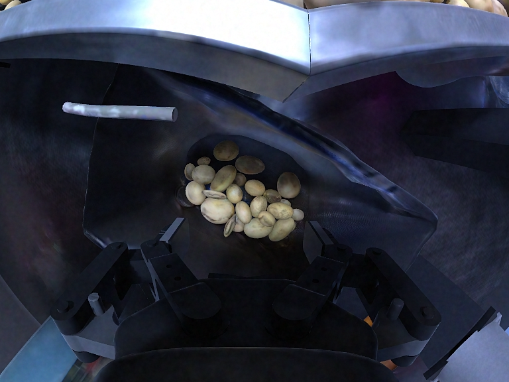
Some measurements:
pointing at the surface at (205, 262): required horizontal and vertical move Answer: 6.7 centimeters to the left; 12.6 centimeters down
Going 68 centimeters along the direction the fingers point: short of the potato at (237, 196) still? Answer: no
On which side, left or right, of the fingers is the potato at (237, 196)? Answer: left
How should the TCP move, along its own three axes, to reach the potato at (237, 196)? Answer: 2.0 centimeters to the left; 5.5 centimeters down; 28.0 centimeters forward
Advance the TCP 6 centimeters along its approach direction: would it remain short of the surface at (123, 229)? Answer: yes
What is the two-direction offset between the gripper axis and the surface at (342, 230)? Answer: 15.3 centimeters to the right; 8.3 centimeters down
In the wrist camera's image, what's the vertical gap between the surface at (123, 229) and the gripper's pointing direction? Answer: 6.4 centimeters down
